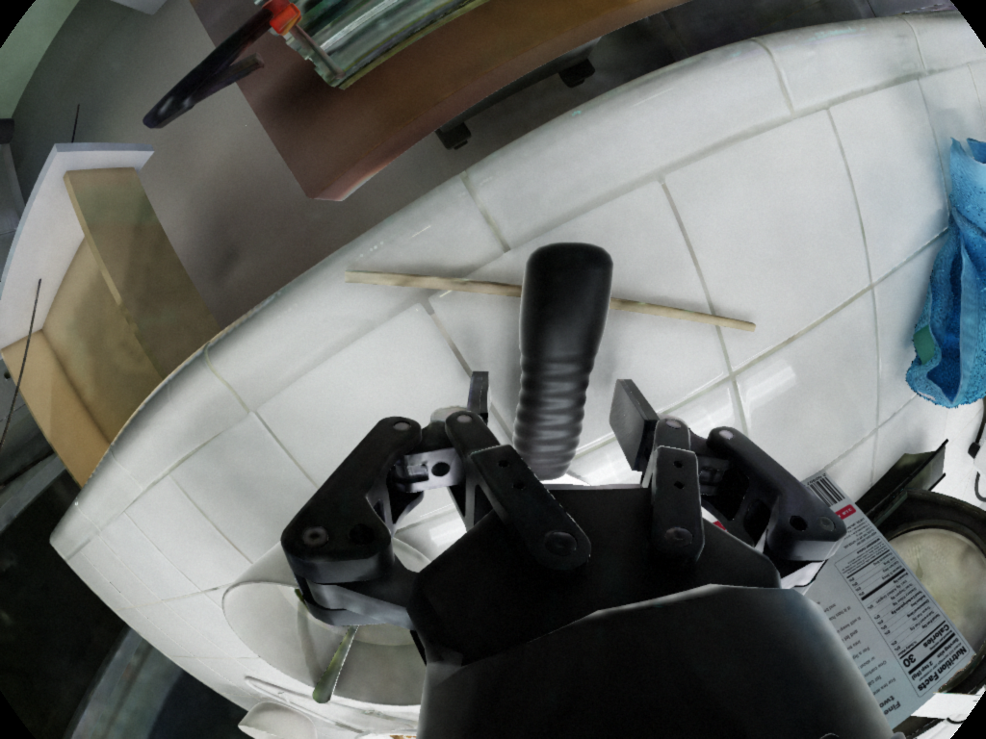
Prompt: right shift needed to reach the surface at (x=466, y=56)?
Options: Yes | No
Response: No

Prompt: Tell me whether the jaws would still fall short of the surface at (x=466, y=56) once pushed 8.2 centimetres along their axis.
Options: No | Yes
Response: Yes

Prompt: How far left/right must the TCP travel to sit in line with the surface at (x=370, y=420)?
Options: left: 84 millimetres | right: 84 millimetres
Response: left: 84 millimetres

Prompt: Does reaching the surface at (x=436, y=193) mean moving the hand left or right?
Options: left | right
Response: left

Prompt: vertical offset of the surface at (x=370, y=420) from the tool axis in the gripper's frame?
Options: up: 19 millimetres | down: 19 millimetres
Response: down: 19 millimetres

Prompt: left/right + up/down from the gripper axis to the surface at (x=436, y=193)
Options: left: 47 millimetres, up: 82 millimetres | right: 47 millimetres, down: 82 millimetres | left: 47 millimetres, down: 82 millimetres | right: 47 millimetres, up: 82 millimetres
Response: left: 47 millimetres, up: 82 millimetres

